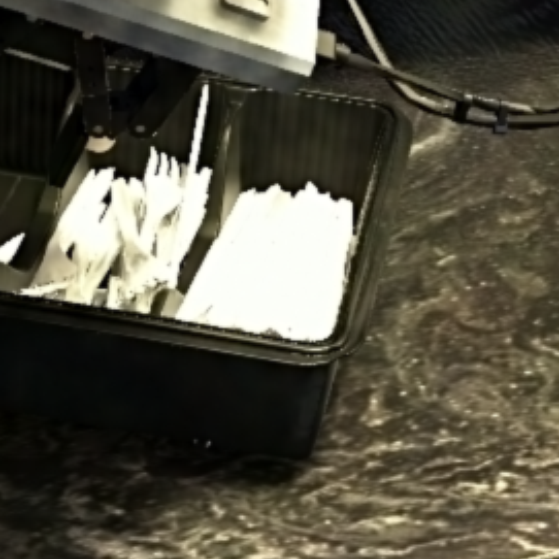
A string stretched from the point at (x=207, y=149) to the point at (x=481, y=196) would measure 165 mm.
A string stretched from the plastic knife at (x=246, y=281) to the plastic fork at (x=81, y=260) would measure 91 mm.
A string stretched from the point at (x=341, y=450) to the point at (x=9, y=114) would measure 294 mm.
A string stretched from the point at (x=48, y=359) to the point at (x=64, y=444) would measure 44 mm.
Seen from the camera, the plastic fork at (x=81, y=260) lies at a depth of 1002 mm.
